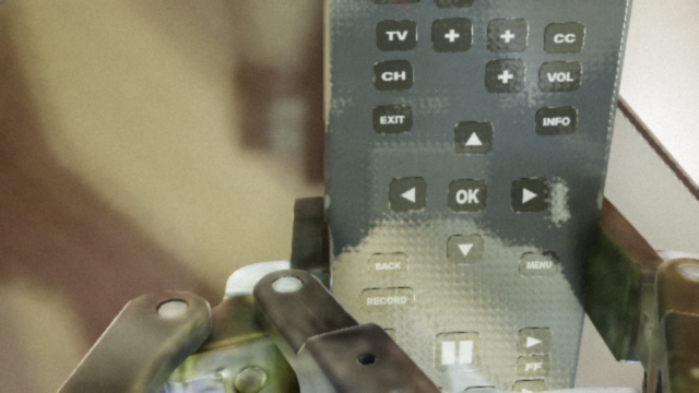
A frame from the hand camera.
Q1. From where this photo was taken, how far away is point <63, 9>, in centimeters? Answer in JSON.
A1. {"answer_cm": 17.8}

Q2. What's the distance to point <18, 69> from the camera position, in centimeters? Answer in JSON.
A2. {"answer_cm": 18.2}

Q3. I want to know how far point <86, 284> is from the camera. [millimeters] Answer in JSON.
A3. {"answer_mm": 205}

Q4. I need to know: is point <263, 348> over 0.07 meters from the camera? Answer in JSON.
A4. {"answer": true}

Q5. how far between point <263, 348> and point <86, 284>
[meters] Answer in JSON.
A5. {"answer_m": 0.104}

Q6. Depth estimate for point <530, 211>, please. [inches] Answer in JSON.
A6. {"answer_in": 5.9}

